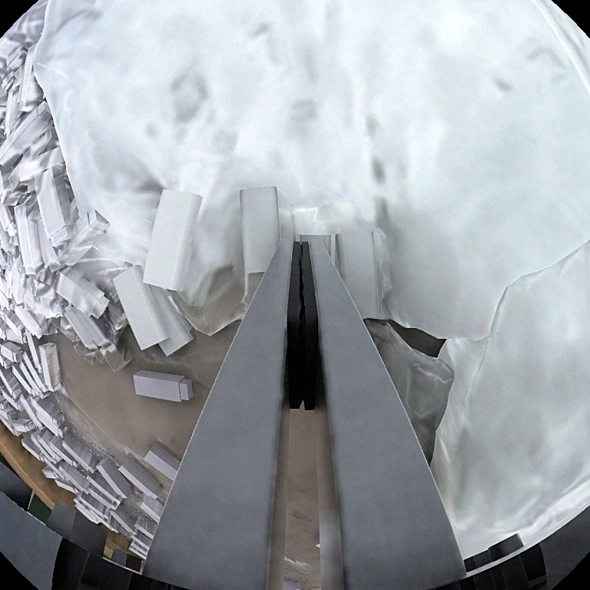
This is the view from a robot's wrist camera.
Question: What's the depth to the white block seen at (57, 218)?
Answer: Approximately 0.064m.

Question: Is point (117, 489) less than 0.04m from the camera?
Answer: Nope.

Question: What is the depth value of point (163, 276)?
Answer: Approximately 0.079m.

